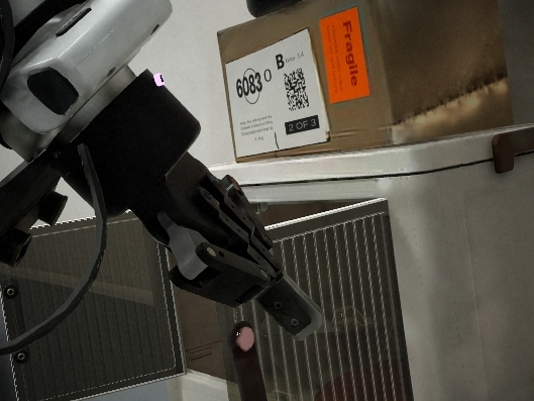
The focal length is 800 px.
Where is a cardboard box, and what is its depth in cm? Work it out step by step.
Pixel: (271, 62)
Endpoints: (224, 86), (504, 51)
Apparent span = √((504 - 224)² + (86 - 51)²) = 282 px
Actual span ≈ 29.9 cm
Depth = focal length × actual span / apparent span = 800 × 29.9 / 282 = 84.8 cm
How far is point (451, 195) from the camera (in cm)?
61.0
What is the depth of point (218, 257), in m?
0.40
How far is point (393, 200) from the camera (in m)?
0.62
